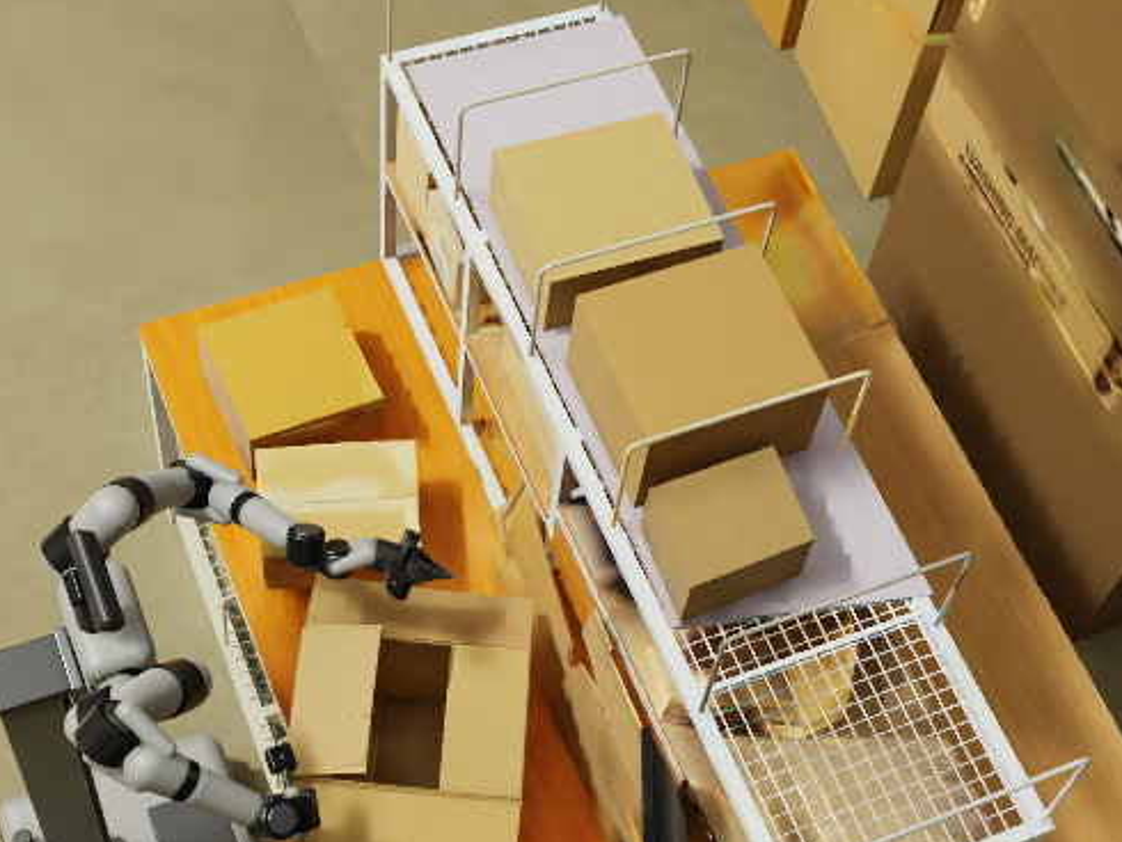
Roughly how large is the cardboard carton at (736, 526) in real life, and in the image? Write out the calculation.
Physical size ~ 25.4 cm
Endpoints: (654, 560), (798, 502)
Size in the image = sqrt((798 - 654)**2 + (560 - 502)**2) = 155 px
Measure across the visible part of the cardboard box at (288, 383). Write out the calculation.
Physical size ~ 31.3 cm
Endpoints: (217, 406), (365, 360)
Size in the image = sqrt((365 - 217)**2 + (406 - 360)**2) = 155 px
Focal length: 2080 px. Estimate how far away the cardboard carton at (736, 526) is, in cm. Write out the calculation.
Depth = focal length * physical size / size in the image = 2080 * 25.4 / 155 = 340.9 cm
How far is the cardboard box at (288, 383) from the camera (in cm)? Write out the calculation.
Depth = focal length * physical size / size in the image = 2080 * 31.3 / 155 = 420.0 cm
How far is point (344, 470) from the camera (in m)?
3.985
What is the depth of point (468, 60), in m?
3.896
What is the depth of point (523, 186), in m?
3.577
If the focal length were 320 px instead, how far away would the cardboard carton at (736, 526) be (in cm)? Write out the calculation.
Depth = focal length * physical size / size in the image = 320 * 25.4 / 155 = 52.4 cm
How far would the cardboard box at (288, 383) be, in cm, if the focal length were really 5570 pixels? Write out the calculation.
Depth = focal length * physical size / size in the image = 5570 * 31.3 / 155 = 1124.8 cm
